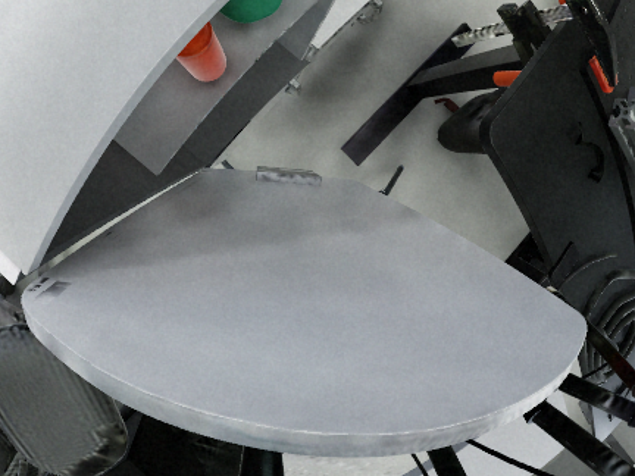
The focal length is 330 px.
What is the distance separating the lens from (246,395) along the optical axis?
67mm

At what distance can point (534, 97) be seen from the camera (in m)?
0.230

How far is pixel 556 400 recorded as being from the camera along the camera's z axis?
0.479m

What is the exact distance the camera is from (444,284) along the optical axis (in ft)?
0.492

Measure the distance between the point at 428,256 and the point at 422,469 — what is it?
0.661 ft

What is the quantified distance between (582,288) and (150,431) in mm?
1096

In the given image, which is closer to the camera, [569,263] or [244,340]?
[244,340]

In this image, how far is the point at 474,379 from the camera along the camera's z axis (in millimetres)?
82

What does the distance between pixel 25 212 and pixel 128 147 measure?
22.3cm

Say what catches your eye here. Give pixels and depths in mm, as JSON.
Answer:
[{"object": "grey chair", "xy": [3, 391], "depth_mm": 455}]

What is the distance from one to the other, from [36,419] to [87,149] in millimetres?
859

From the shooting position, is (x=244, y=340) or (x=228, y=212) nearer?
(x=244, y=340)

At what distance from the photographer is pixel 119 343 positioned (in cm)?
7.4

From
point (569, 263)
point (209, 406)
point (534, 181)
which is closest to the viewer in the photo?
point (209, 406)

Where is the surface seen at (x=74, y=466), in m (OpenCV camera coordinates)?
(-0.629, 0.632, 0.557)

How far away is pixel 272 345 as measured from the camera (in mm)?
88

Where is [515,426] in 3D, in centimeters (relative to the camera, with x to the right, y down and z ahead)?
(38.9, 34.1, 47.5)

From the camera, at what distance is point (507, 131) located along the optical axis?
9.25 inches
